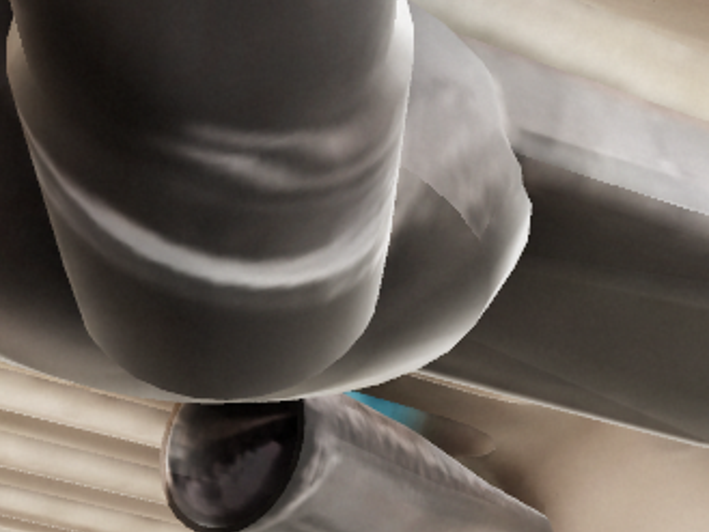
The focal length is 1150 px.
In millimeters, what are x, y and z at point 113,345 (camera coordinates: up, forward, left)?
(-9, 126, 27)

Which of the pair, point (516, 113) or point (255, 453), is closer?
point (516, 113)

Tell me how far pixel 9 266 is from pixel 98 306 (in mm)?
13

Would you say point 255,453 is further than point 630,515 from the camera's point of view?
No

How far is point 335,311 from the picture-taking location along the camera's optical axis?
122 millimetres

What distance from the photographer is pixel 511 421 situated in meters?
0.253

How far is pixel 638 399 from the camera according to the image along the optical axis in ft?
0.659

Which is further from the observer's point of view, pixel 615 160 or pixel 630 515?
pixel 630 515

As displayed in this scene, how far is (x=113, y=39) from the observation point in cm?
8.5

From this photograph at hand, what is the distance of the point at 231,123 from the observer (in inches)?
3.62

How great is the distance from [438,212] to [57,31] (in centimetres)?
5.7

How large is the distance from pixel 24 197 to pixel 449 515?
0.138 meters

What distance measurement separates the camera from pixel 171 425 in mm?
216

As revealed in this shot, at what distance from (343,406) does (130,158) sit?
122 millimetres

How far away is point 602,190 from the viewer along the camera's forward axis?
0.487ft

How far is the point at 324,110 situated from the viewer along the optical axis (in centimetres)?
9.6

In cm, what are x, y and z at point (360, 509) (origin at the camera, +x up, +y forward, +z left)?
(-4.4, 21.0, -0.1)
